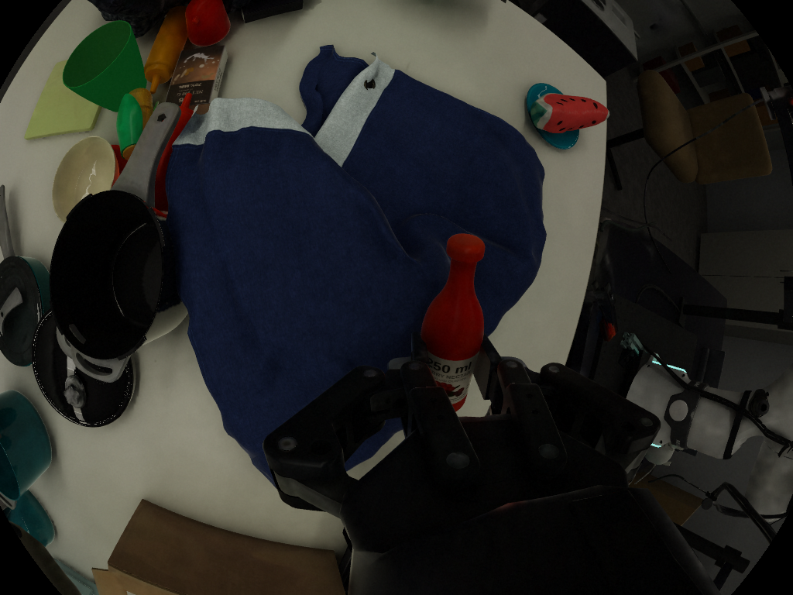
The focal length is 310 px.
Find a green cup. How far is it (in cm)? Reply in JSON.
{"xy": [125, 77], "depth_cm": 14.6}
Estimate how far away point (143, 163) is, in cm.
14.5
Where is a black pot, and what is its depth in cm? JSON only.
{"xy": [124, 271], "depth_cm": 20.3}
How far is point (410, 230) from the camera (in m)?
0.233
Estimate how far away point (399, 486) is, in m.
0.068
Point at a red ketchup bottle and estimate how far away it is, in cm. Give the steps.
Location: (462, 310)
Edges: (425, 312), (484, 328)
Apparent size = √((484 - 425)² + (328 - 312)²) = 61 px
Actual size ≈ 2.9 cm
Depth = focal length × actual size / apparent size = 310 × 2.9 / 61 = 14.7 cm
